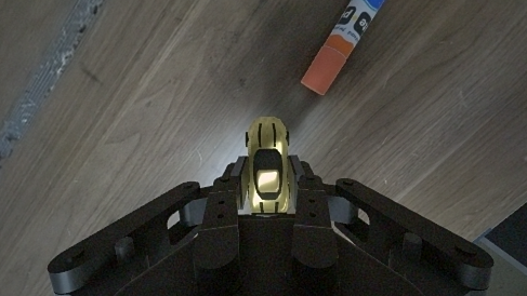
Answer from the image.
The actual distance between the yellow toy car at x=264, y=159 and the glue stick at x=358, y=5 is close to 14.5 centimeters.
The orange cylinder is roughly 2.4 centimeters across.
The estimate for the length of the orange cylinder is 3.7 centimeters.
